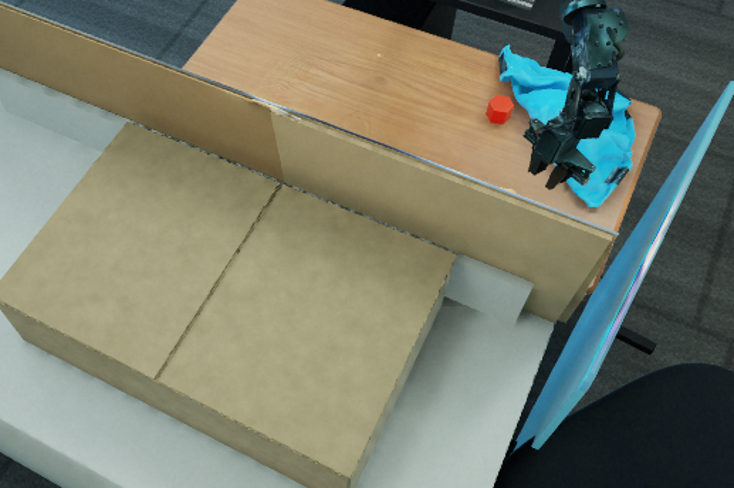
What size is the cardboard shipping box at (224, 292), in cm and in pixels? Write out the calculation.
True size ≈ 50.4 cm
Edge pixels: (57, 209), (404, 382)
Size in pixels = √((404 − 57)² + (382 − 209)²) = 388 px
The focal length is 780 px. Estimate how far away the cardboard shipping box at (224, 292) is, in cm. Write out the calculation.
Distance from the camera = focal length × true size ÷ size in pixels = 780 × 50.4 ÷ 388 = 101.3 cm
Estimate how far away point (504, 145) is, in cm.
109.2
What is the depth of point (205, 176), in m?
1.054
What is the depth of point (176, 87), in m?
0.993
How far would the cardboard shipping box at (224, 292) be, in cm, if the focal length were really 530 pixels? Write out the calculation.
Distance from the camera = focal length × true size ÷ size in pixels = 530 × 50.4 ÷ 388 = 68.8 cm
